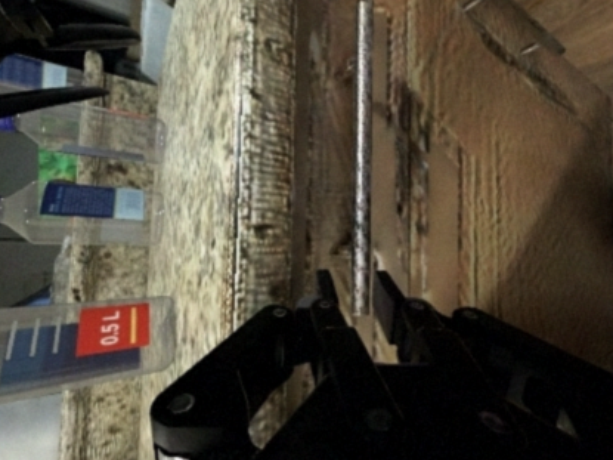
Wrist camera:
1. how far apart the surface at [231, 363] and the clear bottle at pixel [48, 345]
A. 20.2 centimeters B. 9.5 centimeters
A
2. Which of these two is further from the camera: the surface at [124, 108], the clear bottle at pixel [48, 345]?
A. the clear bottle at pixel [48, 345] B. the surface at [124, 108]
B
3. Which is closer to where the photo was taken from, the surface at [346, 247] or the surface at [192, 407]?
A. the surface at [346, 247] B. the surface at [192, 407]
B
4. Depth estimate for the surface at [457, 17], please.
A. 45.3 centimeters B. 29.7 centimeters
B
5. Say which is nearer to the lens: the surface at [14, 102] or the surface at [393, 348].
A. the surface at [393, 348] B. the surface at [14, 102]
B
